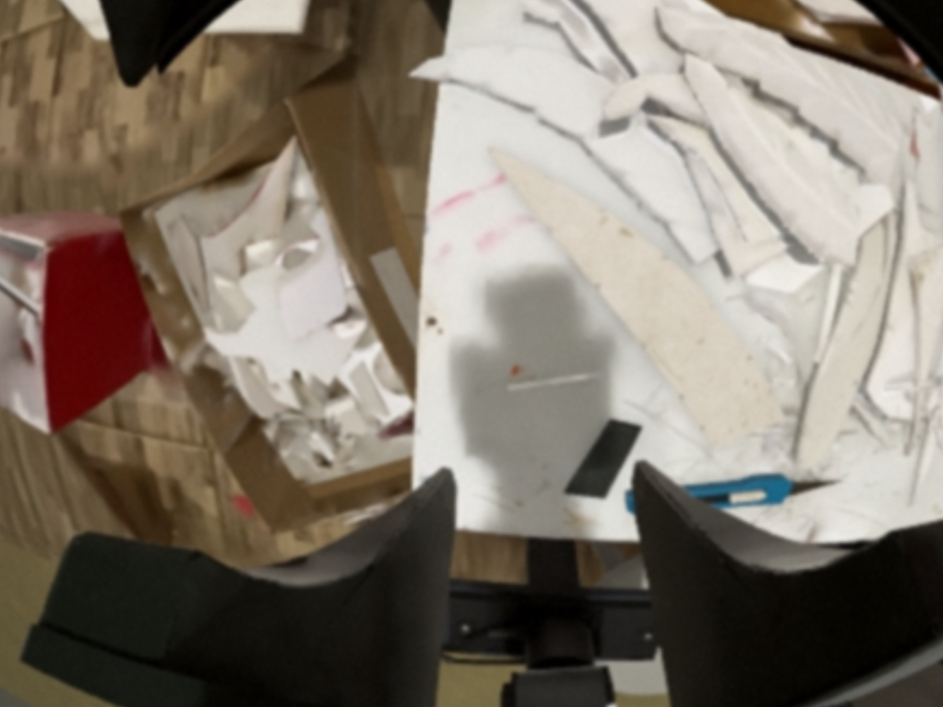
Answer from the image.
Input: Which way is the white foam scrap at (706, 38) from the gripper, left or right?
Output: right
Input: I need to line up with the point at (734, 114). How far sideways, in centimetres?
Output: right 12.3
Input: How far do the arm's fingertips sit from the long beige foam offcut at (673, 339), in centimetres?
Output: 26.0
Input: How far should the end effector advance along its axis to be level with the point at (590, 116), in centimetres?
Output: 26.1
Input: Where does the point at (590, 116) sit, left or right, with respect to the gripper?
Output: right
